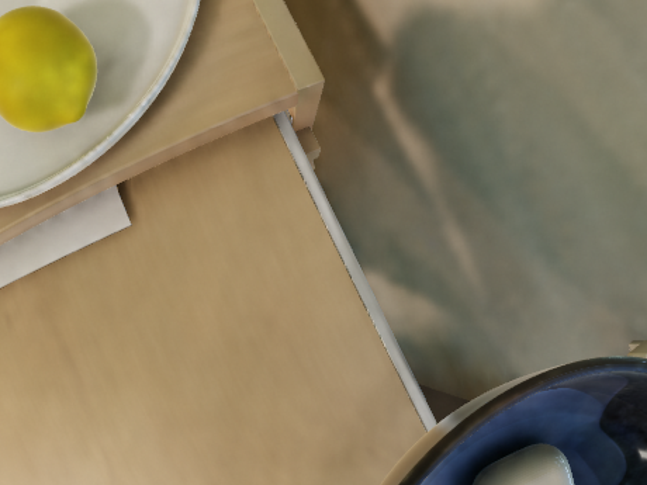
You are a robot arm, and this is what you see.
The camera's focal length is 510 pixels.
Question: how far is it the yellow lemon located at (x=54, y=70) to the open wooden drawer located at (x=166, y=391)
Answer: 190 mm

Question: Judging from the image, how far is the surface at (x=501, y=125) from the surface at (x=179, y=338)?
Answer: 248 mm

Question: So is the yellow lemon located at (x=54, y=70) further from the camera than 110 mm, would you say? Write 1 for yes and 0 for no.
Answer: 1

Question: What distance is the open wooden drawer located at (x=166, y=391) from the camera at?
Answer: 288 mm

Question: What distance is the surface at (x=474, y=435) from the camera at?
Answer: 179 mm

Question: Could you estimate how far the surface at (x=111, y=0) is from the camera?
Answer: 276 mm

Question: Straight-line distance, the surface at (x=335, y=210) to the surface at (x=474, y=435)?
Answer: 725 mm

